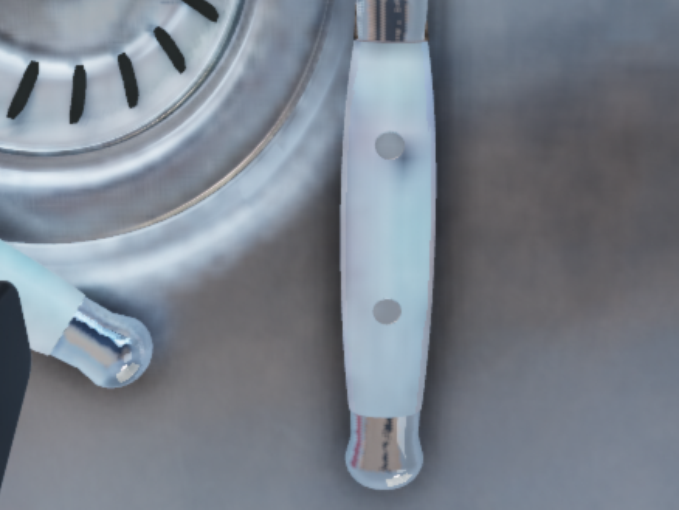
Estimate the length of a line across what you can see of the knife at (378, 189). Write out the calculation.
Real span: about 1.7 cm
Endpoints: (341, 189), (435, 189)
Span in the image = 435 - 341 = 94 px
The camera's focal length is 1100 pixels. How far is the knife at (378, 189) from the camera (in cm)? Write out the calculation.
Depth = focal length * real span / span in the image = 1100 * 1.7 / 94 = 19.9 cm
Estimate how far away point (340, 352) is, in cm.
21.2
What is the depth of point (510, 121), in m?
0.200
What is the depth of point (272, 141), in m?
0.208
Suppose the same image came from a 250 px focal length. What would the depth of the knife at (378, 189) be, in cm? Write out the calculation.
Depth = focal length * real span / span in the image = 250 * 1.7 / 94 = 4.5 cm
